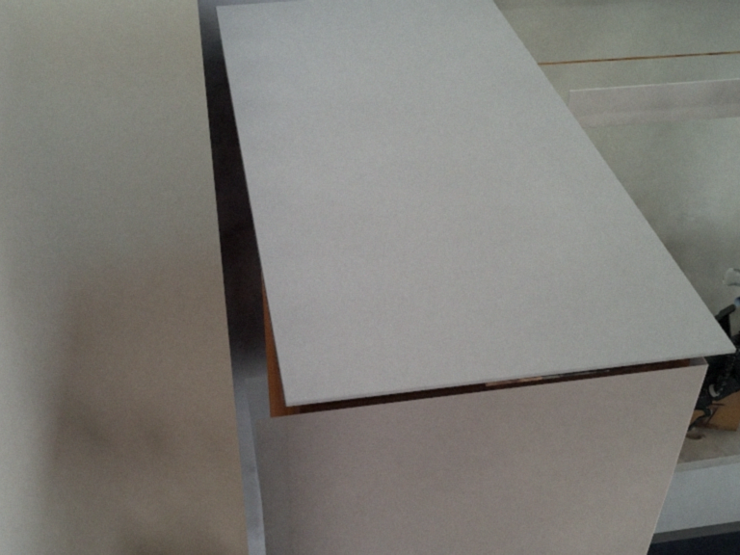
point <290, 408> camera distance: 0.77 m
camera distance point <654, 74> minus point <359, 517>: 0.55 m
larger camera distance point <685, 186> or point <698, 541>: point <698, 541>
far object point <505, 421> vs point <717, 19>: point <717, 19>
